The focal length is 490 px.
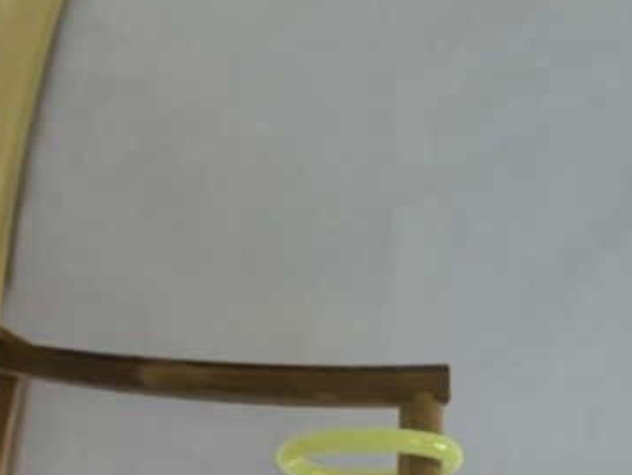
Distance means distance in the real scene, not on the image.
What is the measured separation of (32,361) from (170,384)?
74mm

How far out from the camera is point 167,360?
0.647ft

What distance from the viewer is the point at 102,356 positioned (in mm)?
200

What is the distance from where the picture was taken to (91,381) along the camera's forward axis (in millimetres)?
195

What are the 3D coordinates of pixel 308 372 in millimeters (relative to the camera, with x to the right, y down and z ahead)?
(-2, 53, 190)

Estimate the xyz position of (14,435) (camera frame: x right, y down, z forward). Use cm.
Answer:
(-15.5, 10.6, 20.9)

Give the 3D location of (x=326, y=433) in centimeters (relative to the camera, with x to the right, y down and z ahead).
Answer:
(0.4, 6.6, 15.8)

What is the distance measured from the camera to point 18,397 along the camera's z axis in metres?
0.220

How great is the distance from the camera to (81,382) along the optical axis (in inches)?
7.74

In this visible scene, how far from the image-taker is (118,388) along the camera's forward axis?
196 millimetres

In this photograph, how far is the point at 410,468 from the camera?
0.169 m

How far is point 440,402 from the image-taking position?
0.181m

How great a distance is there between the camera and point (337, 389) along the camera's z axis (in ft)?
0.609
